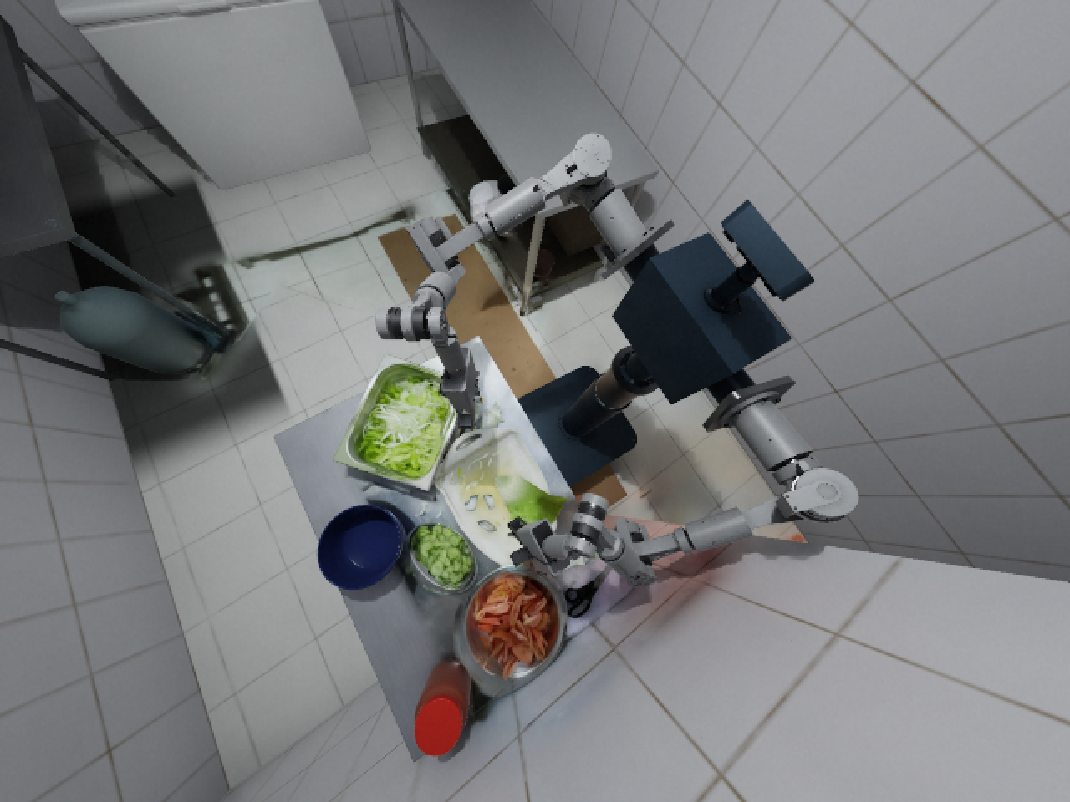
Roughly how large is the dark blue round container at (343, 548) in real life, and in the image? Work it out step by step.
Physical size ≈ 19.5 cm
Opposite edges: (332, 519), (387, 574)
Size in pixels = √((387 − 332)² + (574 − 519)²) = 78 px
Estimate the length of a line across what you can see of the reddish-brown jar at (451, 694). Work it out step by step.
Physical size ≈ 10.5 cm
Opposite edges: (423, 689), (469, 697)
Size in pixels = √((469 − 423)² + (697 − 689)²) = 47 px
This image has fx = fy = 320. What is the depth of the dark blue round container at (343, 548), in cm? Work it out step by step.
Distance = focal length × physical size / size in pixels = 320 × 19.5 / 78 = 80.0 cm
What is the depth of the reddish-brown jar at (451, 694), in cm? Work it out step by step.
Distance = focal length × physical size / size in pixels = 320 × 10.5 / 47 = 71.5 cm
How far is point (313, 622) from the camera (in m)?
1.541
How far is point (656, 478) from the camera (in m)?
1.944
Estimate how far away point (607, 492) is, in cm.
188.2
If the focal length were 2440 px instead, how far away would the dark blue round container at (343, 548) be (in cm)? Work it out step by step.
Distance = focal length × physical size / size in pixels = 2440 × 19.5 / 78 = 610.0 cm
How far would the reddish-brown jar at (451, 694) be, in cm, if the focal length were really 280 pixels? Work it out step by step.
Distance = focal length × physical size / size in pixels = 280 × 10.5 / 47 = 62.6 cm
